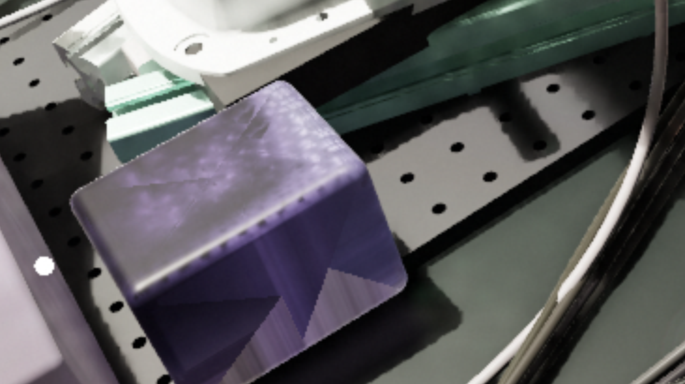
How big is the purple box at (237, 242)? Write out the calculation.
Real size ≈ 9.4 cm
Opposite edges: (129, 307), (366, 166)
Size in the image = √((366 − 129)² + (307 − 166)²) = 276 px
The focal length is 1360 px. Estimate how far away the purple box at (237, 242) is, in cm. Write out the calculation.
Distance = focal length × real size ÷ size in the image = 1360 × 9.4 ÷ 276 = 46.3 cm
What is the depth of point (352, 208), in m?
0.481
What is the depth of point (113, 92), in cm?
59.3
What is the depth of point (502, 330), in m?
0.509
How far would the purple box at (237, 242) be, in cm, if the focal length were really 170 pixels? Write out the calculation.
Distance = focal length × real size ÷ size in the image = 170 × 9.4 ÷ 276 = 5.8 cm
